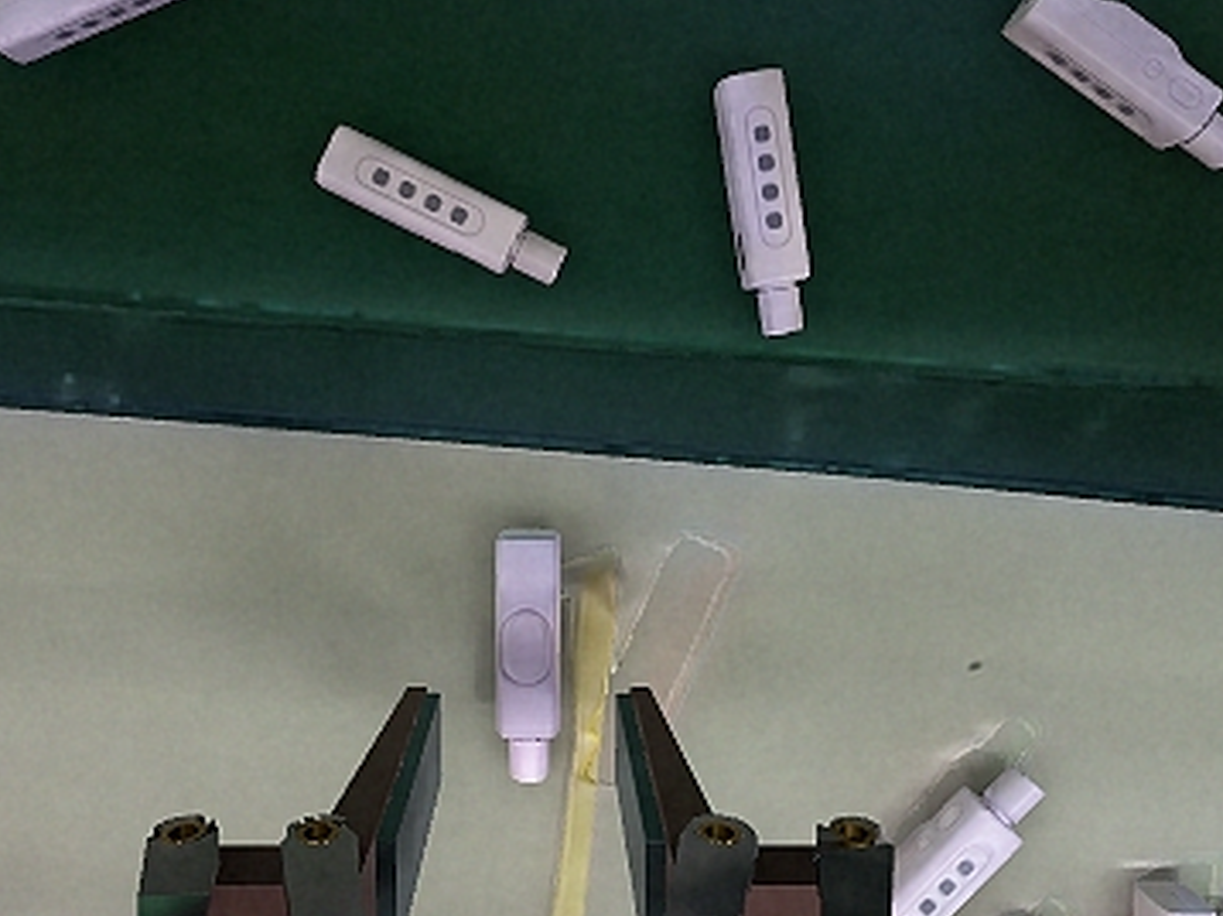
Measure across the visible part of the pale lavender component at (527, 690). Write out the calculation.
Real span ≈ 5.8 cm
Edges: (527, 530), (527, 782)
Span in pixels = 782 − 530 = 252 px
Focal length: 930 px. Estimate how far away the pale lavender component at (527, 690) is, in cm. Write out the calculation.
Depth = focal length × real span / span in pixels = 930 × 5.8 / 252 = 21.4 cm
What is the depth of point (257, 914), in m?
0.124
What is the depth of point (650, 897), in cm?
13.7
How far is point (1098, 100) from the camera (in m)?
0.210
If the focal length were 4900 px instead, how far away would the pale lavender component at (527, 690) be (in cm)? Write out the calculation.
Depth = focal length × real span / span in pixels = 4900 × 5.8 / 252 = 112.8 cm
